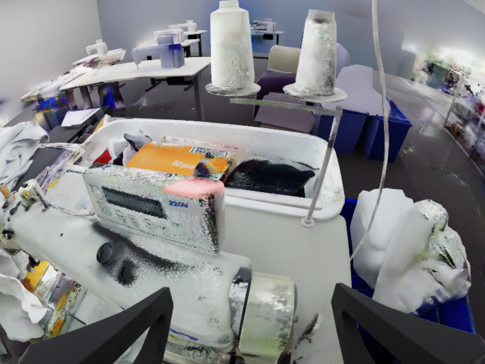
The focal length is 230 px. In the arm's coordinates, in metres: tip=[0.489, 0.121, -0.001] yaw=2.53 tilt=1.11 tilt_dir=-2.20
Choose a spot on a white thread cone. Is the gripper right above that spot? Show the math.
White thread cone: pixel (237, 36)
Spot straight below the gripper: (248, 329)
Offset right in the image ≈ -0.013 m
Offset up in the image ≈ 0.275 m
Image right, in the arm's axes = (cos(yaw), sin(yaw)) = (cos(2.53), sin(2.53)) = (-0.819, 0.574)
Image up, in the arm's axes = (-sin(yaw), cos(yaw)) = (-0.574, -0.819)
Move = offset right × image right + offset up × image up = -0.013 × (-0.819, 0.574) + 0.275 × (-0.574, -0.819) = (-0.147, -0.233) m
Goal = tip + move = (0.489, 0.121) + (-0.147, -0.233) = (0.342, -0.112) m
Length of the move = √((-0.147)² + (-0.233)²) = 0.275 m
Lined up (within 0.02 m)? 0.275 ≥ 0.02, so no
